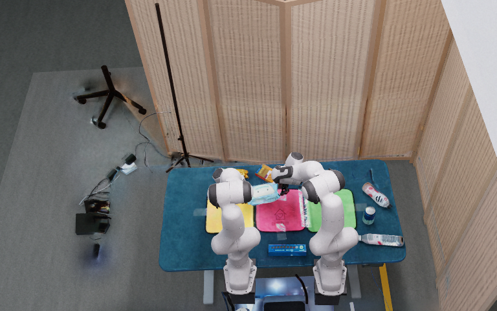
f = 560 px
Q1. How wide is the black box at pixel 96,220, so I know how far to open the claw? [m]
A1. 0.17

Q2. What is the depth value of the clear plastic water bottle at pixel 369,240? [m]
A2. 3.17

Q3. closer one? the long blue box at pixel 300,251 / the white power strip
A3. long blue box

